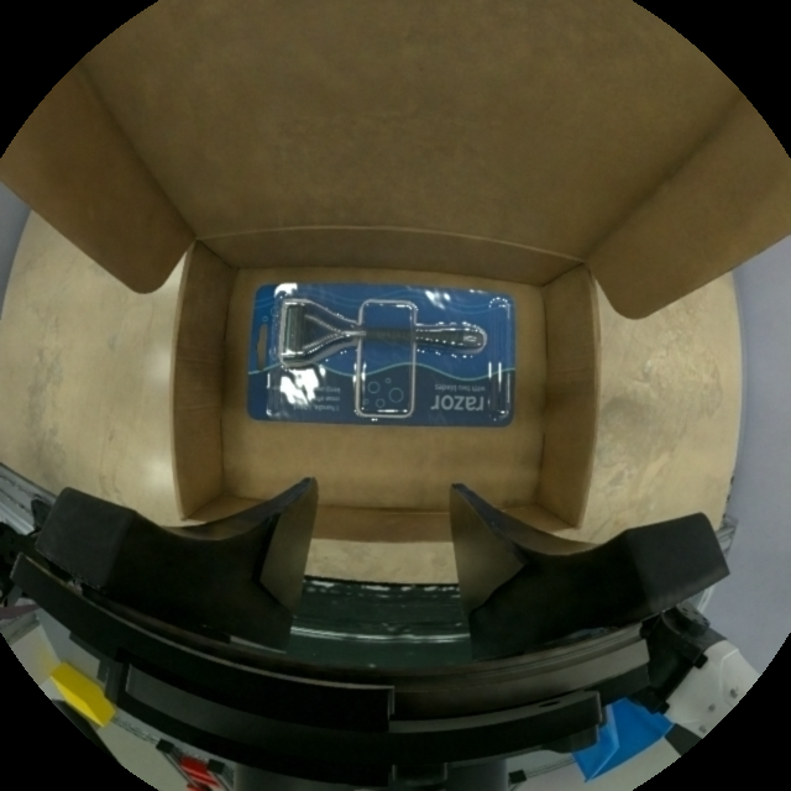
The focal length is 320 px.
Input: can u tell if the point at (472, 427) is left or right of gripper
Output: right
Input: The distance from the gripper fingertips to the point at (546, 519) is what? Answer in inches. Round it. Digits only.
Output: 5
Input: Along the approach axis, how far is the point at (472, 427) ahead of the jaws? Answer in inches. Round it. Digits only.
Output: 3
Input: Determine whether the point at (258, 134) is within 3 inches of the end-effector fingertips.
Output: No.
